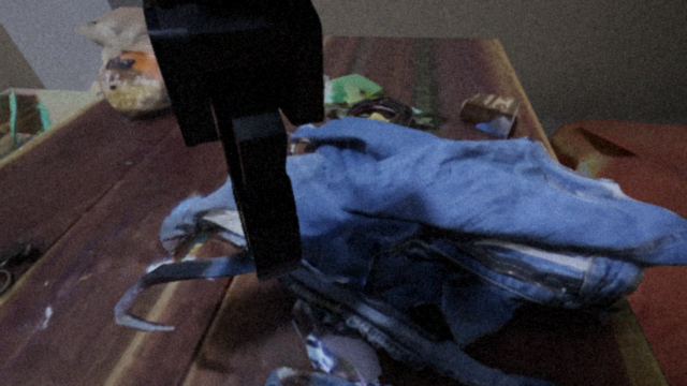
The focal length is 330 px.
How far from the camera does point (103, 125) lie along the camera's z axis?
55.5cm

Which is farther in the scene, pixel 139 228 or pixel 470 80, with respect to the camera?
pixel 470 80

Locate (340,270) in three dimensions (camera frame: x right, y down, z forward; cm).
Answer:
(-0.2, 6.2, 26.2)

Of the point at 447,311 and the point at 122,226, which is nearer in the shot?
the point at 447,311

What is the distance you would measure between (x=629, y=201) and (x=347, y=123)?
303 millimetres

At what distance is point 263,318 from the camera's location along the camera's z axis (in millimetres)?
292

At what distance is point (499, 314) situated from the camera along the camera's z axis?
28.0cm

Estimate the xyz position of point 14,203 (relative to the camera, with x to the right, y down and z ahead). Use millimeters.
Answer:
(-422, 13, 420)

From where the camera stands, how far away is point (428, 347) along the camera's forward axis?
25.6cm

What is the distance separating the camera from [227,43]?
0.103 meters

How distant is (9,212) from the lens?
0.407 metres

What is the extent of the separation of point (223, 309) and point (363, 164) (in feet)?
0.635

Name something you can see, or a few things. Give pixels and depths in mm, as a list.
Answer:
- brown small box (490, 107): 468 mm
- crumpled blue jeans (462, 265): 286 mm
- long denim strip (310, 287): 266 mm
- green packet (345, 95): 557 mm
- thin denim strip (167, 270): 220 mm

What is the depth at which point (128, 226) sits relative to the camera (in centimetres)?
38.2

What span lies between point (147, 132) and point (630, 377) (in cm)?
65.4

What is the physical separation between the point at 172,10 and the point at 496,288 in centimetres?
29.9

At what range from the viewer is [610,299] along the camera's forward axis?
0.277 m

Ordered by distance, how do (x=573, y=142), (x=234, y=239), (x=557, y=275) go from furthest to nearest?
(x=573, y=142) → (x=234, y=239) → (x=557, y=275)
